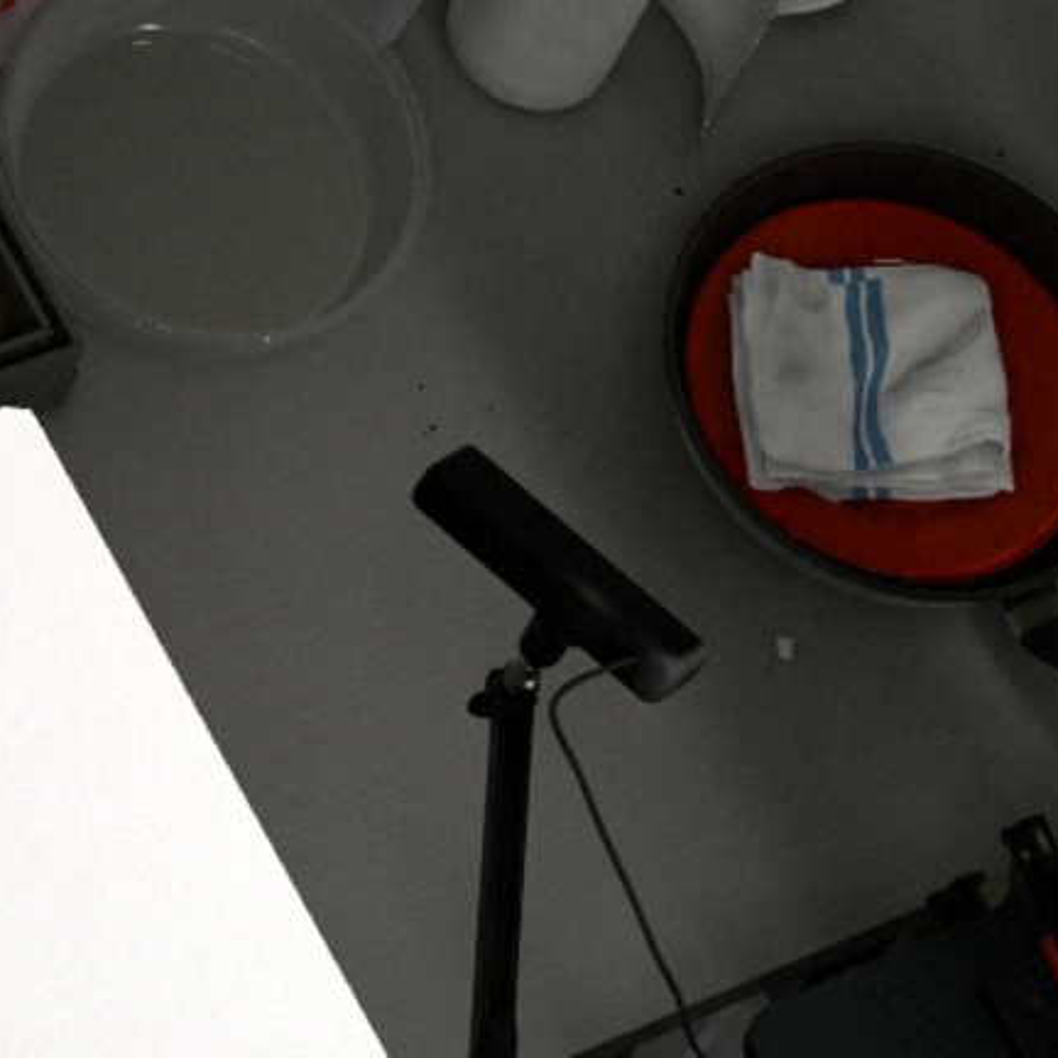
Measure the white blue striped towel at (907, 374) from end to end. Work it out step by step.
Actual span ≈ 16.6 cm
Opposite edges: (732, 378), (1003, 372)
Span in pixels = sqrt((1003 - 732)^2 + (378 - 372)^2) = 271 px
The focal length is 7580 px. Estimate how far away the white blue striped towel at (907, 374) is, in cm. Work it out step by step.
Depth = focal length * actual span / span in pixels = 7580 * 16.6 / 271 = 464.3 cm
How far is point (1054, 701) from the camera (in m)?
4.539
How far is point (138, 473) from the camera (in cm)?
442.5
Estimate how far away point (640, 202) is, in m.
4.614
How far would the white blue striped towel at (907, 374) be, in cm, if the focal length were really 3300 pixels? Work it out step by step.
Depth = focal length * actual span / span in pixels = 3300 * 16.6 / 271 = 202.1 cm
